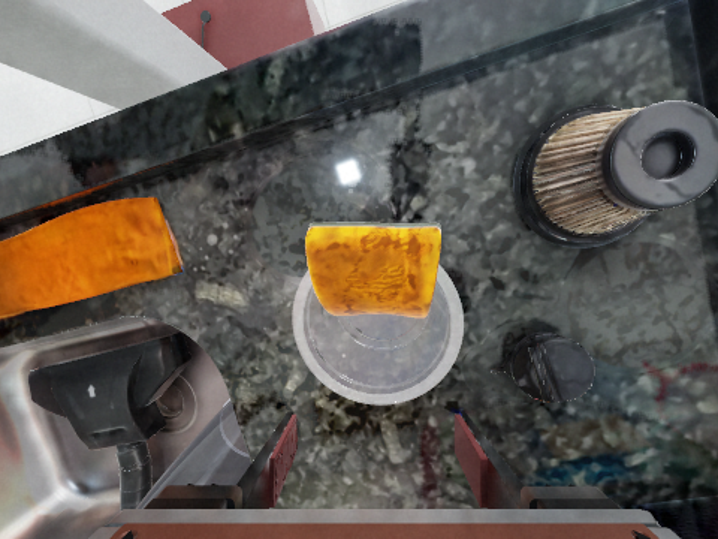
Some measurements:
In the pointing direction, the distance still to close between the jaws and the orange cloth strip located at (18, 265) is 118 mm.
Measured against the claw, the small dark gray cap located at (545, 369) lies right.
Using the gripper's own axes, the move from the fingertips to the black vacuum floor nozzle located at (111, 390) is 355 mm left, 74 mm down and 263 mm forward.
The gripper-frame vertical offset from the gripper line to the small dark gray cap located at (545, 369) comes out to 20 mm up.
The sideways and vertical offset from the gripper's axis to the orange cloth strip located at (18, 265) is 324 mm left and 93 mm up.
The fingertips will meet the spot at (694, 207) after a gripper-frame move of 218 mm right, 132 mm up and 42 mm forward.
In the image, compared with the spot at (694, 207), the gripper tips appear lower.
